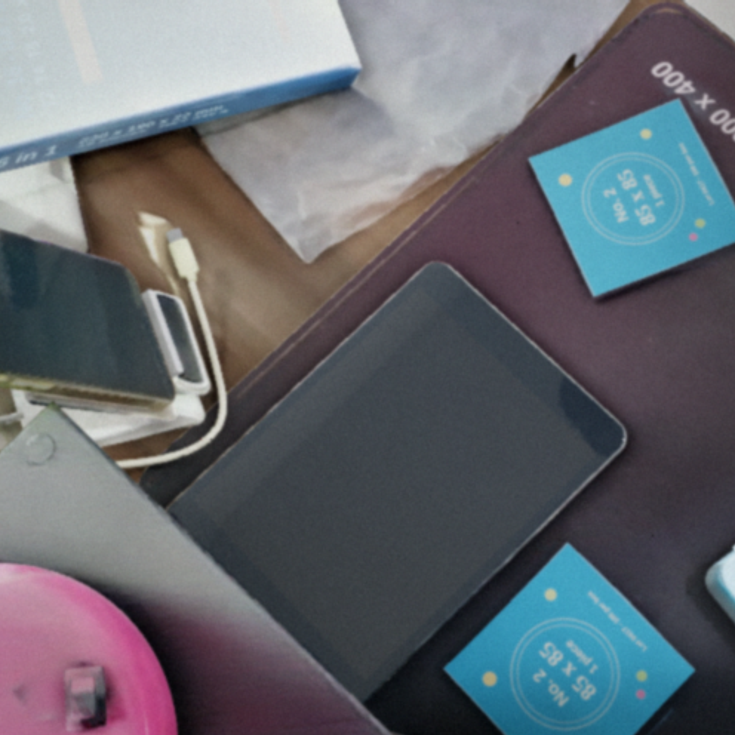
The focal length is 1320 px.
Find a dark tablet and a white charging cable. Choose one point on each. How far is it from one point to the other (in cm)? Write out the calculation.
Dark tablet: pixel (384, 454), depth ≈ 66.6 cm
White charging cable: pixel (188, 267), depth ≈ 70.7 cm
Offset in the image plane ≈ 14.3 cm
Depth offset = 70.7 - 66.6 = 4.1 cm
Total distance = sqrt(offset in the image plane^2 + depth offset^2) = sqrt(14.3^2 + 4.1^2) = 14.9 cm
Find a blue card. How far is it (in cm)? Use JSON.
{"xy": [549, 655], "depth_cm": 63.8}
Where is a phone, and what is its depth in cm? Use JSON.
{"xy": [2, 308], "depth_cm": 58.2}
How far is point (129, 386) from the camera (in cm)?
63.8
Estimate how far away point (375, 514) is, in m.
0.658
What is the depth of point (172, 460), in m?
0.684
